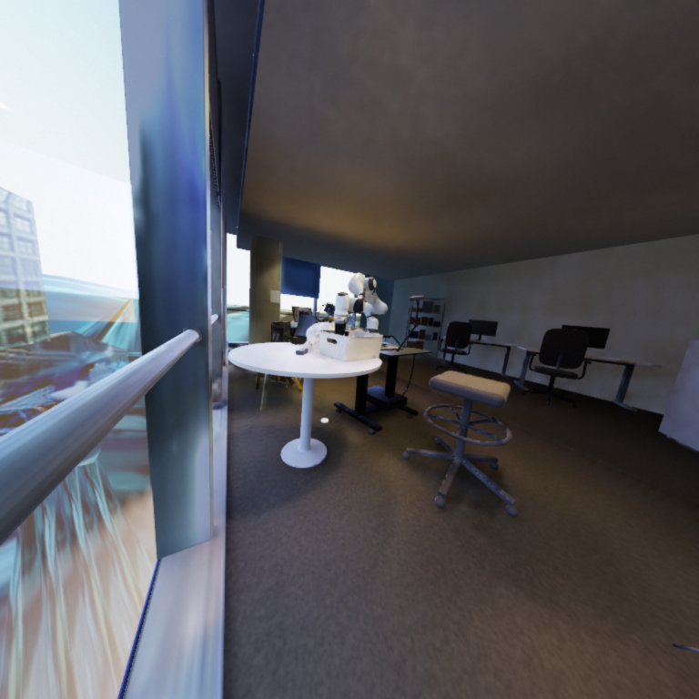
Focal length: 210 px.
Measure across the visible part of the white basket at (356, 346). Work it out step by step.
Actual size ≈ 43.6 cm
Endpoints: (319, 346), (381, 346)
Apparent size = 381 - 319 = 62 px
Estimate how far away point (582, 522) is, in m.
1.173
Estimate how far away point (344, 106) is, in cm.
156.7
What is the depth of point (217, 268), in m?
1.980
